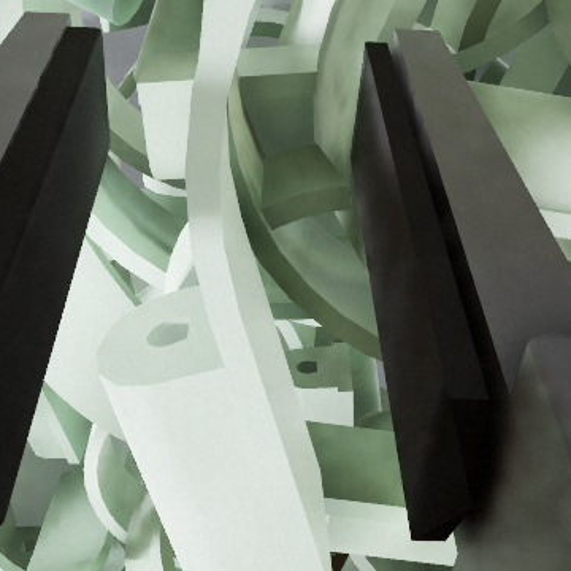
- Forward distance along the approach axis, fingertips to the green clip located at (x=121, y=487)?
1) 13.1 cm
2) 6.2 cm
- 2
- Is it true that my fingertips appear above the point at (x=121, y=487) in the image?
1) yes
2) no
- 1
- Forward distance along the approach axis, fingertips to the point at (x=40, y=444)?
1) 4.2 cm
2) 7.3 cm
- 2
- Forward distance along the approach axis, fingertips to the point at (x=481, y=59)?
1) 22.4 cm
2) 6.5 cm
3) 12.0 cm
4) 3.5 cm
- 4
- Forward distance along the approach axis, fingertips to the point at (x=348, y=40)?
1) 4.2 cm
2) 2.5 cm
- 2
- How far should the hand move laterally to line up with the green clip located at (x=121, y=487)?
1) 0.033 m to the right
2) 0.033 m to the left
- 2
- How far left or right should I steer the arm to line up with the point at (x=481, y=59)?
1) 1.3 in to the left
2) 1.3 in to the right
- 2
